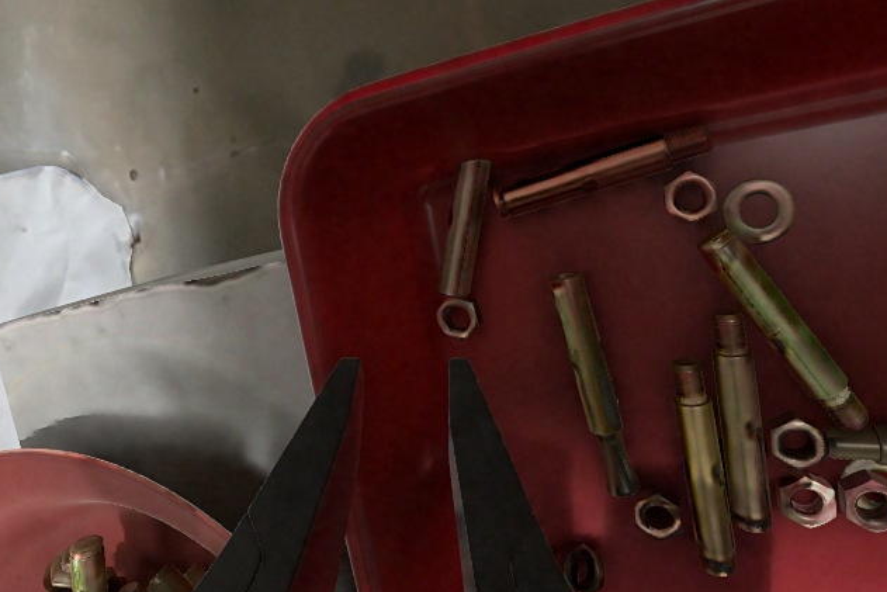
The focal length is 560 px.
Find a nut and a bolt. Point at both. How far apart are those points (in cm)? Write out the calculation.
Nut: at (640, 498), depth ≈ 15.2 cm
Bolt: at (740, 402), depth ≈ 13.7 cm
Offset in the image plane ≈ 3.6 cm
Depth offset = 15.2 - 13.7 = 1.5 cm
Straight-line distance = sqrt(offset in the image plane^2 + depth offset^2) = sqrt(3.6^2 + 1.5^2) = 3.9 cm
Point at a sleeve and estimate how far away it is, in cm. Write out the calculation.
Position in the image: (451, 273)
Edges: (451, 295), (474, 160)
Size in pixels = sqrt((474 - 451)^2 + (295 - 160)^2) = 137 px
True size ≈ 3.8 cm
Distance from the camera = focal length * true size / size in pixels = 560 * 3.8 / 137 = 15.5 cm
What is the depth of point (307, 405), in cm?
18.8
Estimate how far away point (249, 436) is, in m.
0.197
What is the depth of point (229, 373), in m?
0.196
